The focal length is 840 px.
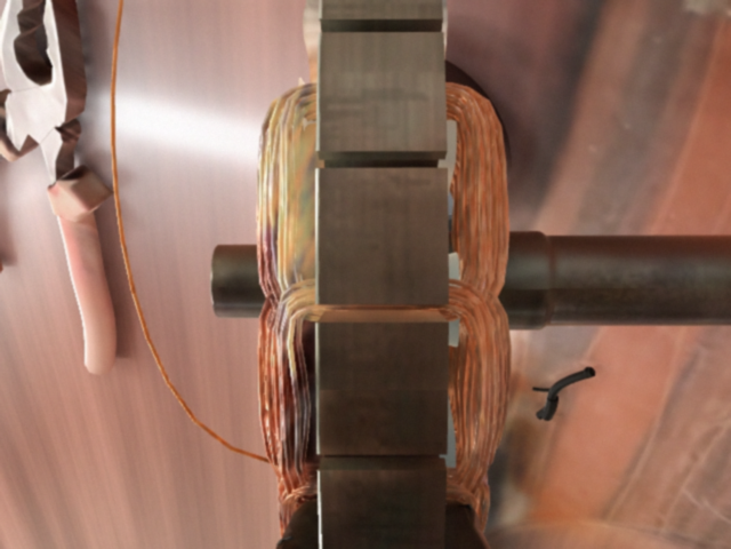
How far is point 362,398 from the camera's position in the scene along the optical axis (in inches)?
3.07

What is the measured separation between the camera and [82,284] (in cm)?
36.8

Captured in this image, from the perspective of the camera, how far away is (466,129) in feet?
0.306

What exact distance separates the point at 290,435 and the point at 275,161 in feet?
0.101

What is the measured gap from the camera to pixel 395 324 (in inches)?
3.04

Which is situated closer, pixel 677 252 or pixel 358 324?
pixel 358 324

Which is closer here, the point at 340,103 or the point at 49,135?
the point at 340,103

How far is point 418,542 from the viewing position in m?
0.082

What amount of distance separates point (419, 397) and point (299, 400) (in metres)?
0.020

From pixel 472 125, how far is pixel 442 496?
0.040 m

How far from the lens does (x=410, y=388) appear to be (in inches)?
3.06

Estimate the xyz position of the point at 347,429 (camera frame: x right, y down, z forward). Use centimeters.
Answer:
(-0.2, 1.4, 7.9)

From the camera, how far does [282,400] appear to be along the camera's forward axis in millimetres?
92

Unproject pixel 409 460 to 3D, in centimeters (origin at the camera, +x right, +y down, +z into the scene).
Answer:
(0.4, 1.8, 8.1)

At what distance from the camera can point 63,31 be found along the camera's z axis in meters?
0.282

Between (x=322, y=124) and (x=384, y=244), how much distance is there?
0.013 metres

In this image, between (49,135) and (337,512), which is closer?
(337,512)
